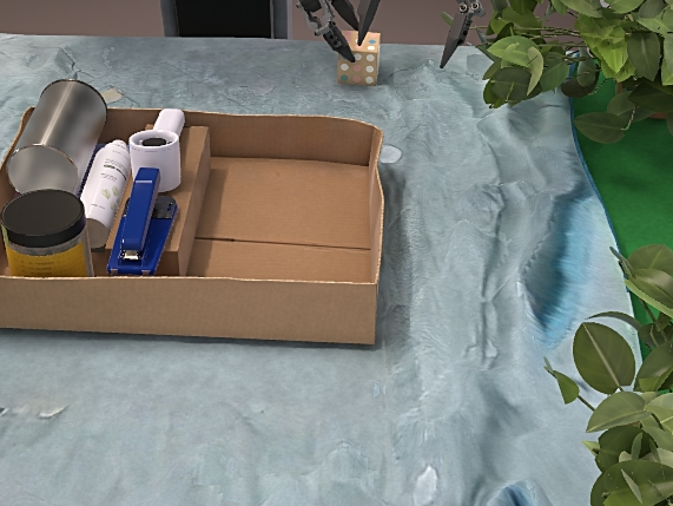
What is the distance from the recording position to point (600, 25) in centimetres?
135.6

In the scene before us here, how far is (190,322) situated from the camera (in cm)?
117.0

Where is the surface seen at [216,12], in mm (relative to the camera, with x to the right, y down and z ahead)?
(-194, -389, 1812)

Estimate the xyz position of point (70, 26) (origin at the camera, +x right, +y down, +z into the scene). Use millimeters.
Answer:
(-763, -649, 3227)

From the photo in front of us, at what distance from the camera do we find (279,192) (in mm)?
1394

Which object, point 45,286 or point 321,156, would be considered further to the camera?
point 321,156

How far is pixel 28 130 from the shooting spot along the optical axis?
1290 millimetres

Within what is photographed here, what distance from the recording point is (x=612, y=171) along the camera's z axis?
4.809 feet

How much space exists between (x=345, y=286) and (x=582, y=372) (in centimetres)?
30.9

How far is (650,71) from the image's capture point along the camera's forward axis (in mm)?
1320

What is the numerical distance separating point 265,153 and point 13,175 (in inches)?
12.69

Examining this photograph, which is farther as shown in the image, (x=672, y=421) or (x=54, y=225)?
(x=54, y=225)

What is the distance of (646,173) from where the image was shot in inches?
57.62

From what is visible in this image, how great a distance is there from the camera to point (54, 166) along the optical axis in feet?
4.474

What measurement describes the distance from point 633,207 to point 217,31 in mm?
783

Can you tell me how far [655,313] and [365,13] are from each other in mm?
470

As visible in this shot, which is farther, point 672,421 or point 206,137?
point 206,137
